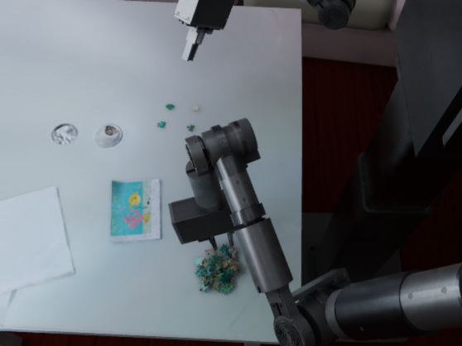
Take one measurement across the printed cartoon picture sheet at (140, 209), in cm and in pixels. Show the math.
Physical size: about 10.4 cm
Opposite edges: (111, 210), (159, 209)
Size in pixels = sqrt((159 - 111)^2 + (210 - 209)^2) = 48 px
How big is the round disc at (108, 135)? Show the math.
Physical size: about 6.8 cm
Opposite edges: (92, 135), (122, 135)
Size in pixels = 122 - 92 = 30 px
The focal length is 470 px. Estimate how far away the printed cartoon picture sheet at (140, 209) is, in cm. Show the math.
Distance from the camera = focal length * physical size / size in pixels = 470 * 10.4 / 48 = 101.8 cm
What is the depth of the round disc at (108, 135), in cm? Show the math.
Distance from the camera = focal length * physical size / size in pixels = 470 * 6.8 / 30 = 106.5 cm
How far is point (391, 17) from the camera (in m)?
1.961
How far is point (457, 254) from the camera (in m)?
1.824
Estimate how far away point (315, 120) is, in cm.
207.1
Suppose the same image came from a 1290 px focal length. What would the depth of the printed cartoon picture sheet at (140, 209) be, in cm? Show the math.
Distance from the camera = focal length * physical size / size in pixels = 1290 * 10.4 / 48 = 279.5 cm
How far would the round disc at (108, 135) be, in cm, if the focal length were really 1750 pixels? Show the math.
Distance from the camera = focal length * physical size / size in pixels = 1750 * 6.8 / 30 = 396.7 cm
